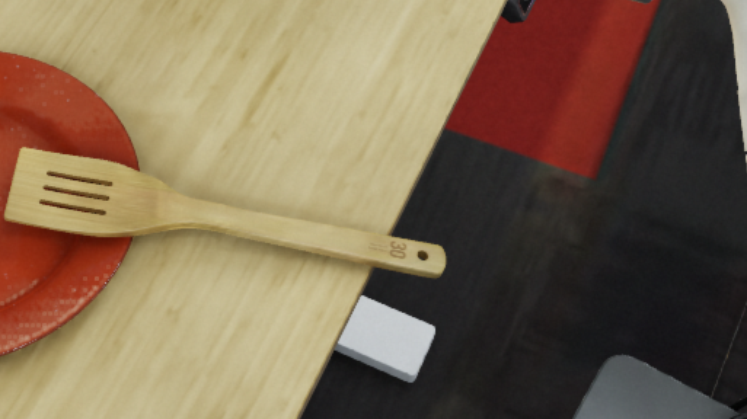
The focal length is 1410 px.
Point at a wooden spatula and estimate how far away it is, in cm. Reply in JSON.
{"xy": [152, 207], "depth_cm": 95.1}
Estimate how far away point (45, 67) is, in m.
1.02
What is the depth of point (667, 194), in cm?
196.7
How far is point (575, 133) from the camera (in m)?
2.02
